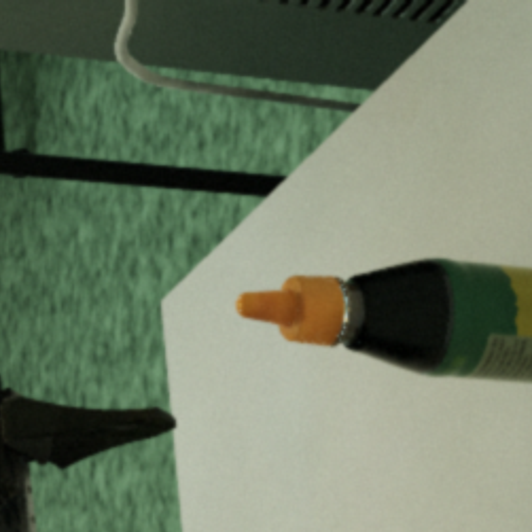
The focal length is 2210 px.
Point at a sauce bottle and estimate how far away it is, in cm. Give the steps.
Location: (484, 299)
Opposite edges: (465, 379), (473, 263)
Span in the image = √((473 - 465)² + (379 - 263)²) = 116 px
True span ≈ 5.4 cm
Distance from the camera = focal length · true span / span in the image = 2210 · 5.4 / 116 = 102.9 cm
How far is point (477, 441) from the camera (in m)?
1.15
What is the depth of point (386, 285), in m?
1.01
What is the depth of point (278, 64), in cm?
157.8
